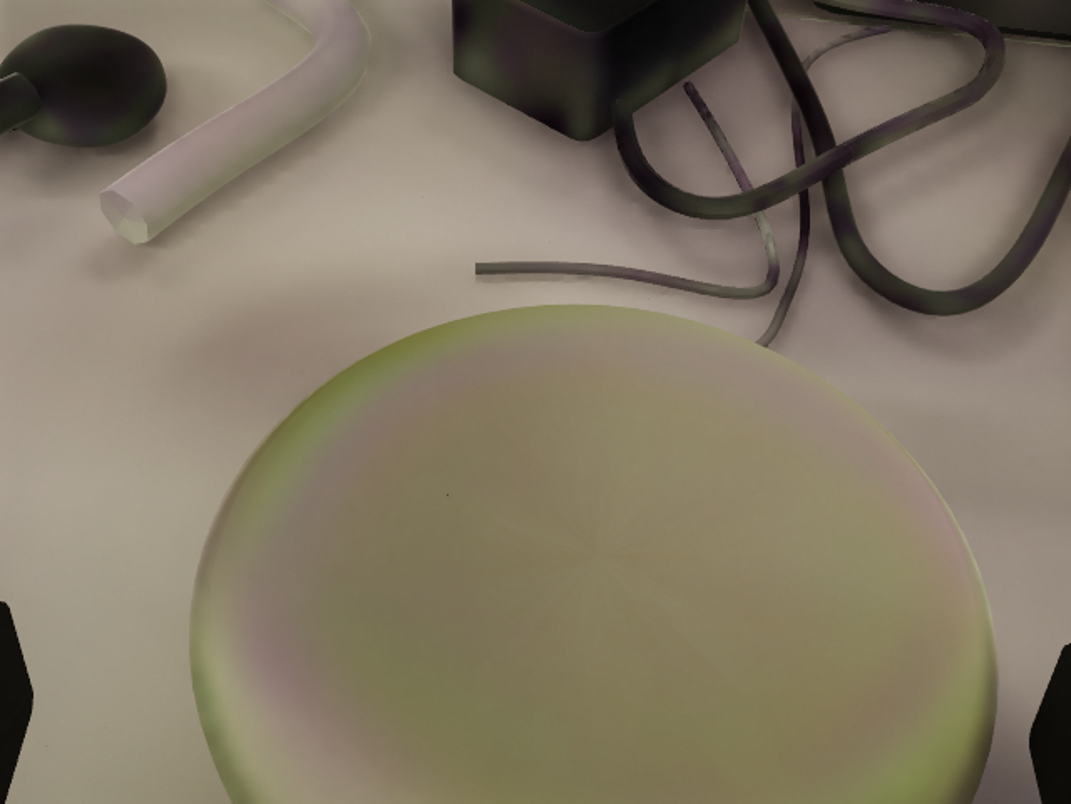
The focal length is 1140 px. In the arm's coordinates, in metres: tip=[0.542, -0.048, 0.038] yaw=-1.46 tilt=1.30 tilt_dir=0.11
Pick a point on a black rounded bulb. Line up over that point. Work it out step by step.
Black rounded bulb: at (117, 69)
Spot straight below the gripper: (533, 693)
Error right in the picture: about -0.110 m
Error up in the picture: about 0.203 m
Picture right, in the arm's axes = (cos(yaw), sin(yaw)) = (cos(-1.46), sin(-1.46)) = (0.111, -0.994)
Picture up, in the arm's axes = (-sin(yaw), cos(yaw)) = (0.994, 0.111)
Move = error right * picture right + error up * picture up = -0.110 * (0.111, -0.994) + 0.203 * (0.994, 0.111) = (0.190, 0.132) m
Target = tip + move = (0.542, -0.048) + (0.190, 0.132) = (0.732, 0.084) m
Length of the move = sqrt(0.190^2 + 0.132^2) = 0.231 m
Already lined up (within 0.02 m)? 0.231 >= 0.02, so no
